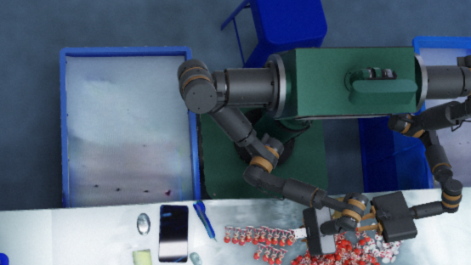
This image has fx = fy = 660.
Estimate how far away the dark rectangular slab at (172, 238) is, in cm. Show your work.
Physical span ≈ 17.4 cm
Opposite edges: (172, 262), (174, 204)
Apparent span = √((174 − 172)² + (262 − 204)²) = 58 px
Distance from the camera = focal length × physical span ÷ apparent span = 660 × 17.4 ÷ 58 = 198.0 cm
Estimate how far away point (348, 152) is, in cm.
294.9
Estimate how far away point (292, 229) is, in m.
2.05
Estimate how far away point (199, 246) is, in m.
2.02
